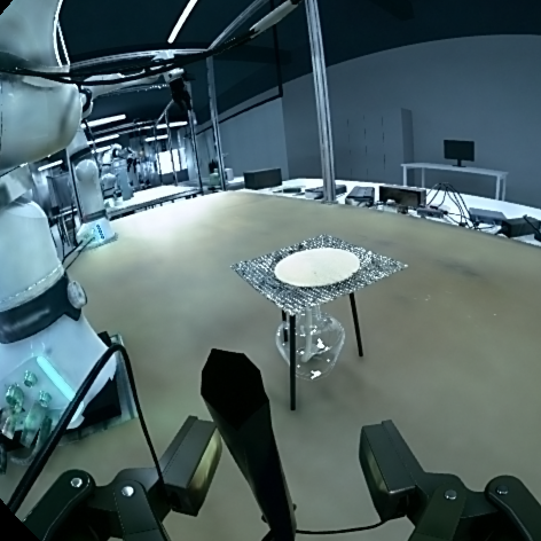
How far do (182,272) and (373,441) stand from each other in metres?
0.593

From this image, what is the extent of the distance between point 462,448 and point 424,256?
45.4 cm

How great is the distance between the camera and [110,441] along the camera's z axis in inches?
8.39

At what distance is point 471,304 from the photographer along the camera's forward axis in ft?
1.104

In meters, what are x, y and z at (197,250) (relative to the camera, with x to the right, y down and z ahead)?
(-0.215, -0.057, 0.756)

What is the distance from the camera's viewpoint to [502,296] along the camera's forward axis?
330 mm

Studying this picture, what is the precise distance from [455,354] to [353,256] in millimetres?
192

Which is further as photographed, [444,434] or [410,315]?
[410,315]

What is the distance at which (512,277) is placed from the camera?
367 mm

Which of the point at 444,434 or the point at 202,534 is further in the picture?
the point at 444,434

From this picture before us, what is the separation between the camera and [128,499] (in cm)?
5.2

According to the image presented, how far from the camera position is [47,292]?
0.207m

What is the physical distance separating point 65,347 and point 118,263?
23.78 inches

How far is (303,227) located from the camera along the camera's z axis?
0.829 m

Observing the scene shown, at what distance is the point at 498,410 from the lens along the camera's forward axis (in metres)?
0.170

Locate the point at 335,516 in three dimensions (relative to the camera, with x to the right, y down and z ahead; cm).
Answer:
(4.3, 19.3, 13.7)

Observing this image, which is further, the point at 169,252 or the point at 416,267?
the point at 169,252

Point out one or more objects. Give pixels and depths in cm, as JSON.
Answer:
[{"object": "dark box", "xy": [256, 178], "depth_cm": 188.6}, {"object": "wire gauze", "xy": [318, 271], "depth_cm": 23.3}, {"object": "black tripod", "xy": [291, 347], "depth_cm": 22.5}]
